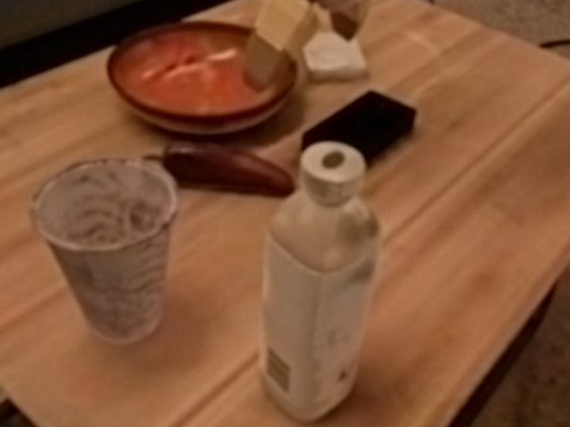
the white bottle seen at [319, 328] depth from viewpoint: 409 millimeters
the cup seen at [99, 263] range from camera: 450 millimeters
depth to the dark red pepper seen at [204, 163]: 653 millimeters
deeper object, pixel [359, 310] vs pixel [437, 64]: pixel [437, 64]
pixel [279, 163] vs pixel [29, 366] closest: pixel [29, 366]
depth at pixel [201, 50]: 840 millimeters
